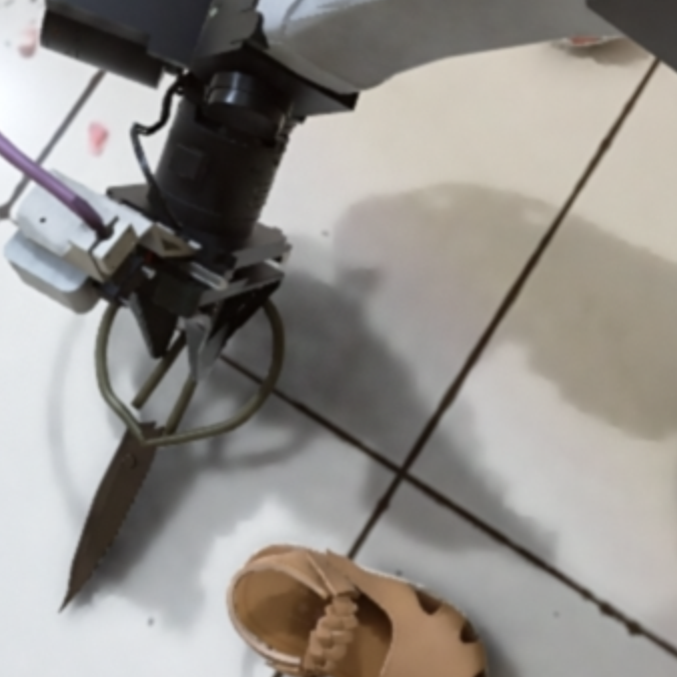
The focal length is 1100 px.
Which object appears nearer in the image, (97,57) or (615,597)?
(97,57)

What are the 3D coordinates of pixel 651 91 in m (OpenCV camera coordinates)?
(0.185, -0.146, 0.638)

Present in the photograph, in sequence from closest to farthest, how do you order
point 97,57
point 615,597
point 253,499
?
point 97,57 → point 615,597 → point 253,499

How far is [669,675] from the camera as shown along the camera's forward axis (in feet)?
1.933

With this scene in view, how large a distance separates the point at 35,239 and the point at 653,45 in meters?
0.289

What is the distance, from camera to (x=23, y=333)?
2.243 ft

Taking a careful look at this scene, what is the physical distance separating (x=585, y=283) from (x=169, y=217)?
0.251 m

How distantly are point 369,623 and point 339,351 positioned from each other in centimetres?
15.2

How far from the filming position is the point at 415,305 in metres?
0.643

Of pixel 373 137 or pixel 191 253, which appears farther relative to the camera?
pixel 373 137

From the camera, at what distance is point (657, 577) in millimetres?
597

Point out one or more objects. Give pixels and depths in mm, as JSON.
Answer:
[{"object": "brown sandal", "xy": [417, 655], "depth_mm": 570}, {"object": "scissors", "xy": [123, 471], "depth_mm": 635}]

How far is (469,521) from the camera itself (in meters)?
0.619

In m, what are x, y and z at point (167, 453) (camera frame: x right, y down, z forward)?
(-0.101, 0.067, 0.655)

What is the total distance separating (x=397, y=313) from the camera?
644 mm

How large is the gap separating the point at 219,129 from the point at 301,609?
266 millimetres

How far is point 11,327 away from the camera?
2.250ft

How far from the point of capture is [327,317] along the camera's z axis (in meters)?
0.651
